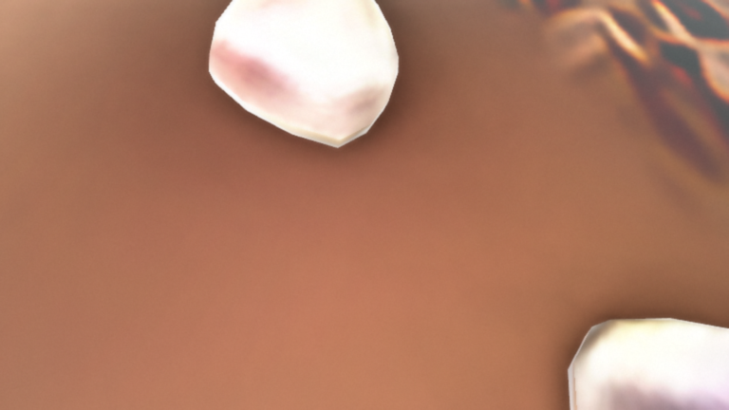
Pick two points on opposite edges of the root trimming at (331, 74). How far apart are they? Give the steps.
Actual span ≈ 4.1 cm
Endpoints: (210, 74), (397, 74)
Span in pixels = 397 − 210 = 187 px
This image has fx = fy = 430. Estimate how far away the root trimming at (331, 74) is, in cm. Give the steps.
Depth = focal length × actual span / span in pixels = 430 × 4.1 / 187 = 9.4 cm
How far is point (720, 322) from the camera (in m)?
0.085
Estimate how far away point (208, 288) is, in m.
0.077
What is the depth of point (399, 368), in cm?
7.3
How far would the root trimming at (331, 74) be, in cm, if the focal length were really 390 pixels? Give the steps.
Depth = focal length × actual span / span in pixels = 390 × 4.1 / 187 = 8.6 cm
